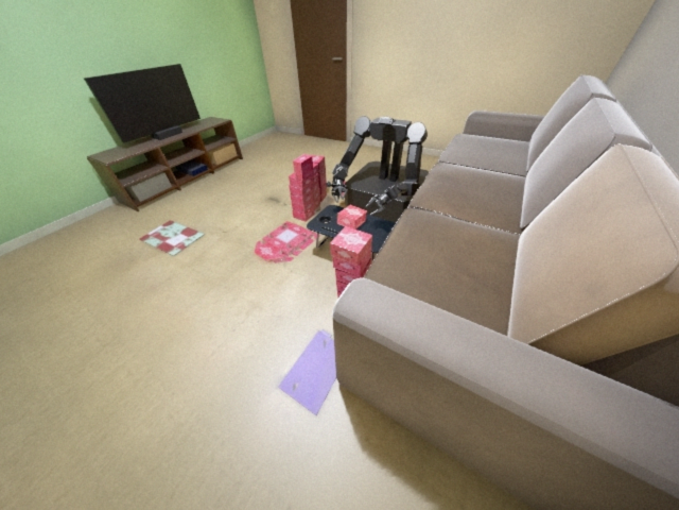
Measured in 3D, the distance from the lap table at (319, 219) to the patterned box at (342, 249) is 0.73 metres.
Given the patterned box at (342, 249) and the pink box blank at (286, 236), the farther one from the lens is the pink box blank.
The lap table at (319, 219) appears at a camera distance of 1.74 metres.
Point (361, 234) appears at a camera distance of 1.12 metres.
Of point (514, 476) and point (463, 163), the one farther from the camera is point (463, 163).
